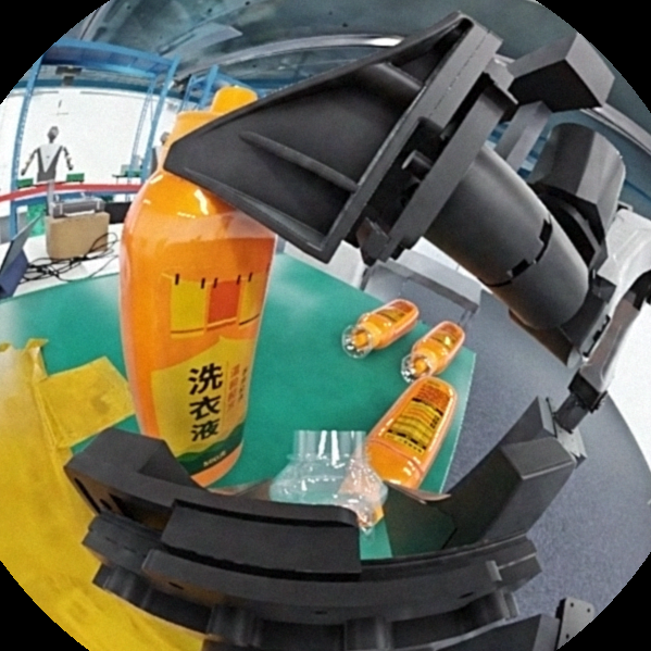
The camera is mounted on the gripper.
### Is the spot at pixel (531, 299) nearer the camera than the tablet at (23, 261), or is it the reverse?
spot at pixel (531, 299)

### Of the orange bottle at (384, 320) and the spot at pixel (308, 134), which lies nearer to the camera?
spot at pixel (308, 134)

### Distance between the tablet at (23, 261) and the orange bottle at (384, 320) please
[millimetres]
970

### I need to know which is nearer the camera, the spot at pixel (309, 320) or the spot at pixel (311, 415).
spot at pixel (311, 415)

### I'm trying to figure out if the spot at pixel (358, 258) or the spot at pixel (462, 212) is closer to the camera. Which?
spot at pixel (462, 212)

### Along the viewing direction, how far away is the spot at pixel (58, 428) (millimetres)?
186

### Report the point-to-point distance between the spot at pixel (358, 258) and the spot at pixel (309, 320). [millimetres]
1096

